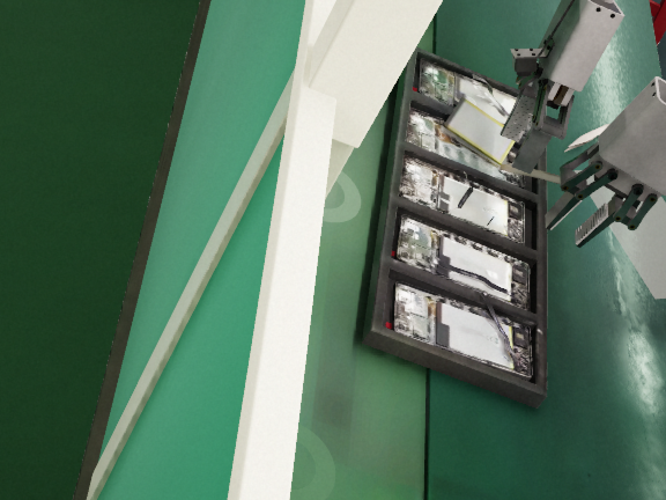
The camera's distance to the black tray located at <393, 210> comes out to 1.53 meters.
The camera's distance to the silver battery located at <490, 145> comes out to 1.68 meters.
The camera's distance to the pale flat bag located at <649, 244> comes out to 1.71 meters.
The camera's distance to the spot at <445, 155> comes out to 1.64 meters.
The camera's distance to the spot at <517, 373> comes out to 1.44 meters.
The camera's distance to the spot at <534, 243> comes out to 1.59 meters.
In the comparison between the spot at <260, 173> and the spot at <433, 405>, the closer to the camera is the spot at <260, 173>.
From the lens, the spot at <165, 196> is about 1.44 meters away.
